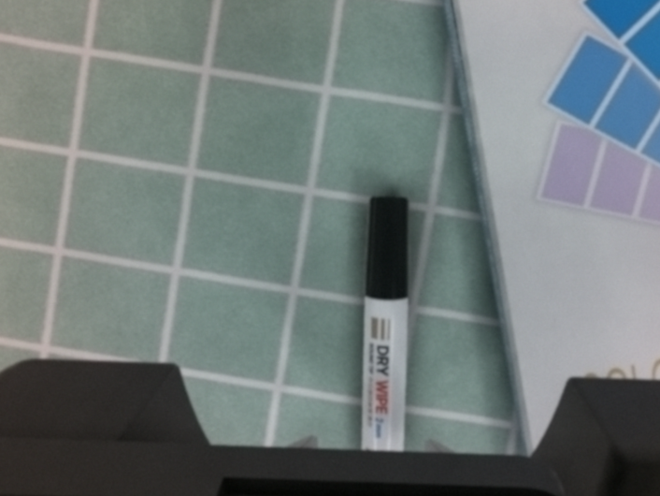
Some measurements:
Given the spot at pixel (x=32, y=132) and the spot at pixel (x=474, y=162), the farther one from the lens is the spot at pixel (x=32, y=132).
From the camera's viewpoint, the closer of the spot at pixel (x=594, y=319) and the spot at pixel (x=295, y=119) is the spot at pixel (x=594, y=319).
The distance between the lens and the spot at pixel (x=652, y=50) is 128 mm.
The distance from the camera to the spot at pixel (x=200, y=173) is 173 mm.
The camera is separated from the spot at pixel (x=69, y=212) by 181 mm.
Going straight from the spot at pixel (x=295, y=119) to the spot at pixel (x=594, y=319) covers 128 mm.
